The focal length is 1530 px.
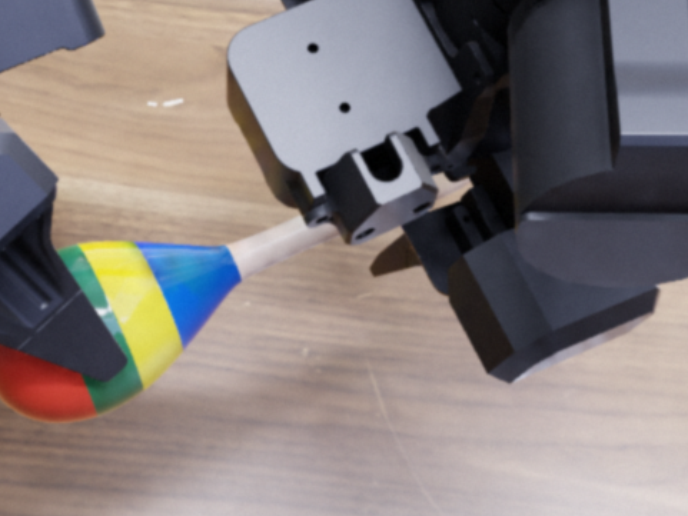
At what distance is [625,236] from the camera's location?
36.4 centimetres

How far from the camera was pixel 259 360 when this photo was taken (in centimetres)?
66.0

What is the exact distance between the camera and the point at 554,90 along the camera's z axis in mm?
359

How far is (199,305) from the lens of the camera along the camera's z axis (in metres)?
0.537

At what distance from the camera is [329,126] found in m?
0.427

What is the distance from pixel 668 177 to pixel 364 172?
0.098 metres

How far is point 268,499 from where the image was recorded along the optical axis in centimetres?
63.6

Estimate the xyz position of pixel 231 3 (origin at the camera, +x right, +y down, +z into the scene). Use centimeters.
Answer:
(-5.4, -12.1, 72.9)

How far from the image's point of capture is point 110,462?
2.110 feet

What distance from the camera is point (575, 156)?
1.137 feet

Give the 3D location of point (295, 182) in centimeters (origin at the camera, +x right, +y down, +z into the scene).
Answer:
(-1.4, -2.1, 42.9)

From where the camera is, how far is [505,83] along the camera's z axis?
1.411ft

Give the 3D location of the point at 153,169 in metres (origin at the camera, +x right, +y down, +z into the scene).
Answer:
(-0.086, -0.040, 0.696)
